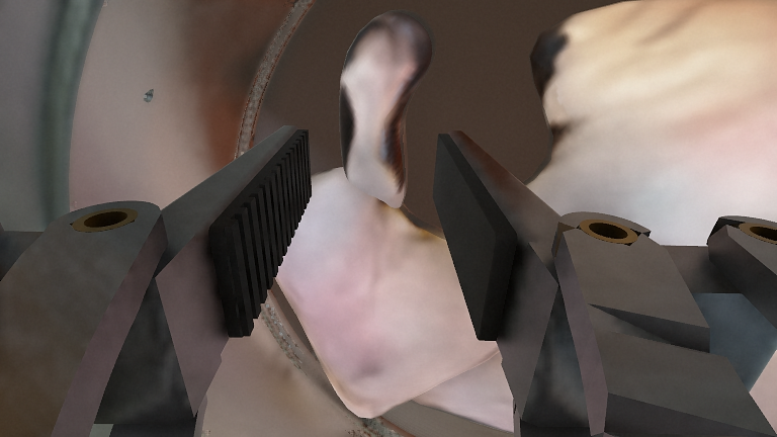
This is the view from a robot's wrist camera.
Query: How much does the wrist need to advance for the fingertips to be even with pixel x=487, y=390?
Result: approx. 2.7 centimetres
Query: Distance and direction, both horizontal and vertical, from the gripper's aim to pixel x=487, y=390?
Result: right 5.6 centimetres; down 13.1 centimetres
Query: Which way, and how far, should the hand shift sideways to be centered on pixel x=488, y=397?
Result: right 5.7 centimetres
Query: Is the gripper going to be short of pixel x=488, y=397 even after moving 1.1 centimetres in the direction it points? (Y/N)
Result: Y
Query: am I lined up on pixel x=770, y=5 to within 5 centimetres
(Y/N)
Result: N
Query: How far in front of the tool tip does pixel x=770, y=5 sit along the approach axis, ignoring sideways offset?
Result: approx. 0.6 centimetres
